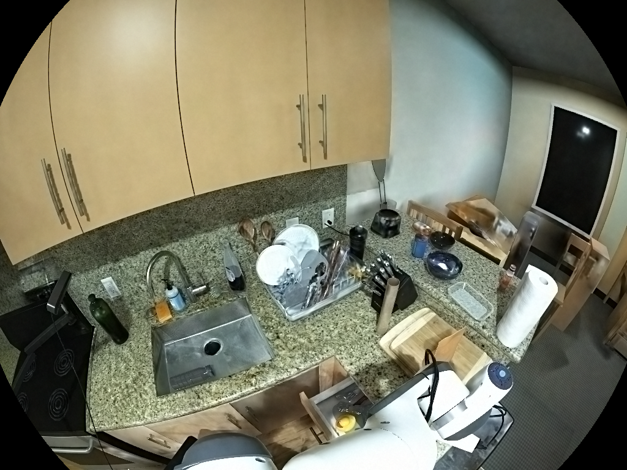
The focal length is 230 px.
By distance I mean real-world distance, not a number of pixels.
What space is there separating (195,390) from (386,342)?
2.463 ft

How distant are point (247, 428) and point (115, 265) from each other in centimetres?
103.8

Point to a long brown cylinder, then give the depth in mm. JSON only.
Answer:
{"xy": [393, 288], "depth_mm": 729}

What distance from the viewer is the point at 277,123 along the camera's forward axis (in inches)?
25.63

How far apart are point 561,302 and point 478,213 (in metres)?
1.135

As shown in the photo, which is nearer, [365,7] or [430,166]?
[365,7]

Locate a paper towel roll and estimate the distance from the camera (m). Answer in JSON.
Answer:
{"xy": [532, 297], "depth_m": 0.495}

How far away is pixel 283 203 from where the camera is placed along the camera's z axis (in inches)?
44.48

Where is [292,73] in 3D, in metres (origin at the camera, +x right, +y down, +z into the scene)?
(-0.063, -0.496, 0.594)

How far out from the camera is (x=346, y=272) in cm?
119.5

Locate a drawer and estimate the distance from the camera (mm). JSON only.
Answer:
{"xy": [324, 404], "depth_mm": 726}

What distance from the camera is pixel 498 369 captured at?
28.9 centimetres

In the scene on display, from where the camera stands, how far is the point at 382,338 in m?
0.833

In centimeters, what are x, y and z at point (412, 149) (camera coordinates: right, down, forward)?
(69.9, -60.0, 146.3)

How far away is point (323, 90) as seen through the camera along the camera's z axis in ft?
2.194

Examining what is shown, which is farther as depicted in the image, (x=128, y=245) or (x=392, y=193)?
(x=392, y=193)

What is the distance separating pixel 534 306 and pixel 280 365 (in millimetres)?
918

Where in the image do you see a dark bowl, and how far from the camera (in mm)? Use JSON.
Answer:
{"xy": [449, 269], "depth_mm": 1005}

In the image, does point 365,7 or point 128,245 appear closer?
point 365,7

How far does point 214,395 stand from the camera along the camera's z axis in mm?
637

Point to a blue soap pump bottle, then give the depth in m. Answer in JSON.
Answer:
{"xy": [172, 299], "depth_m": 0.929}

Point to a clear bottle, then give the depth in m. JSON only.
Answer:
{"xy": [237, 278], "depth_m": 1.054}

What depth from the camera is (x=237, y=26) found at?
44.3 cm
